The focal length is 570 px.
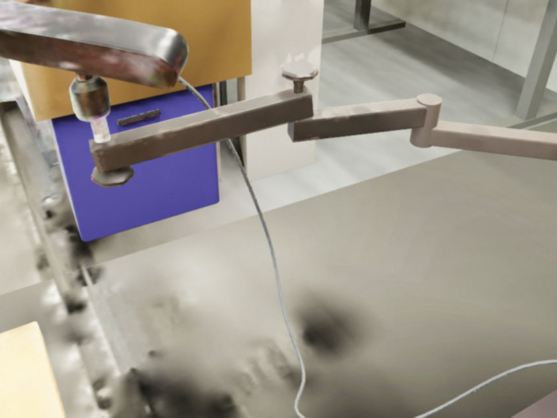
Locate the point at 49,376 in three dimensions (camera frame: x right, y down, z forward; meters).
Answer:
(-0.239, 0.175, 0.582)

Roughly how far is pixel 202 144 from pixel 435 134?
0.231 m

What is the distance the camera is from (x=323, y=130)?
0.529 meters

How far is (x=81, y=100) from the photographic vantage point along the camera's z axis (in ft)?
1.434

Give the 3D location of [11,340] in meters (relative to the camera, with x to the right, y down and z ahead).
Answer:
(-0.297, 0.146, 0.619)

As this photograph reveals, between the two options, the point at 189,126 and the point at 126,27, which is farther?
the point at 189,126

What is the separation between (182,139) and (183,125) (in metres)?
0.013

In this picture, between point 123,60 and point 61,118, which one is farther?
point 61,118

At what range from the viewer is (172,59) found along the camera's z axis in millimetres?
396

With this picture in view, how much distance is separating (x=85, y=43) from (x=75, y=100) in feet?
0.184

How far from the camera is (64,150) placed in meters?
1.718

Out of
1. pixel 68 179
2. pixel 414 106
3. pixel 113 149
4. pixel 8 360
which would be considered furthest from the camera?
pixel 68 179

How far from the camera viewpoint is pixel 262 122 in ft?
1.653

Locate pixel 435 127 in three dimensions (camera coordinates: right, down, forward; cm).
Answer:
(15.4, -8.0, 56.2)

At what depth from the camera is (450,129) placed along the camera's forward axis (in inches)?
21.97

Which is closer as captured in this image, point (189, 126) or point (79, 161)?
point (189, 126)

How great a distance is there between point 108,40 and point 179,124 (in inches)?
4.13

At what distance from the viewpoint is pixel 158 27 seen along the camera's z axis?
407 millimetres

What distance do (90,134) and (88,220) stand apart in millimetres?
320

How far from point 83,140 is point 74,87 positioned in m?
1.373

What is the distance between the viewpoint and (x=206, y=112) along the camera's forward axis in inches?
19.55

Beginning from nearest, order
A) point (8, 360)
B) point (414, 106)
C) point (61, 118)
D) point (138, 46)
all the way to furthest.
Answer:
point (138, 46) → point (414, 106) → point (8, 360) → point (61, 118)

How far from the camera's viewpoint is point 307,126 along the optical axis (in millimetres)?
521
